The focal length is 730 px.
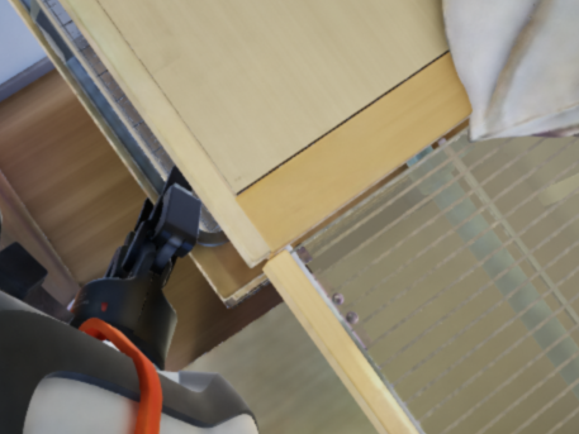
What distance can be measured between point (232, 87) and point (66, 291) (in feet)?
3.496

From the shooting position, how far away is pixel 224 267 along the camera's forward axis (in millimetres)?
587

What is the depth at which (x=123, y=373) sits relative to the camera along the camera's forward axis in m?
0.234

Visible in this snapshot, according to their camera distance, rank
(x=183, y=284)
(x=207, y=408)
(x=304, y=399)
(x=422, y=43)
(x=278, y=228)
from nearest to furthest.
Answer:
(x=207, y=408), (x=278, y=228), (x=422, y=43), (x=304, y=399), (x=183, y=284)

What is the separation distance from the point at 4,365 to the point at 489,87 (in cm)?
39.5

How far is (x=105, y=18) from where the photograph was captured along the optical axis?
0.479 meters

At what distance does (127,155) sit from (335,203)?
0.206 meters

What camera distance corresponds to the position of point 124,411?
9.28 inches

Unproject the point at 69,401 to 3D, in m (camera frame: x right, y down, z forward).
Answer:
(-0.063, 0.053, 0.206)

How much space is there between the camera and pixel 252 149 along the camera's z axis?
1.559ft

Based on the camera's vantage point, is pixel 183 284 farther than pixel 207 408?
Yes

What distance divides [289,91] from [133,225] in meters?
1.052

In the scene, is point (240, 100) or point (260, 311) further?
point (260, 311)

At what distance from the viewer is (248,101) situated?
481 millimetres

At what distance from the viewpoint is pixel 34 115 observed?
1.499 m

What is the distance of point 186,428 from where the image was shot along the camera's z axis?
285 millimetres

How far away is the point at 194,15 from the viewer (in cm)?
48.7

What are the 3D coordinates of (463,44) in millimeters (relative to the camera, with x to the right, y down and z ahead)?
(117, -116, 493)

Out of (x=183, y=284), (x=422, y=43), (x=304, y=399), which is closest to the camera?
(x=422, y=43)

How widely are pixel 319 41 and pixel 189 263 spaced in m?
1.036

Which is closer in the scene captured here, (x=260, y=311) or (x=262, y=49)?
(x=262, y=49)

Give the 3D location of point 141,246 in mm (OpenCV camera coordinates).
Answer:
(-111, 22, 542)

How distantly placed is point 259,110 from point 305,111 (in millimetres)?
31
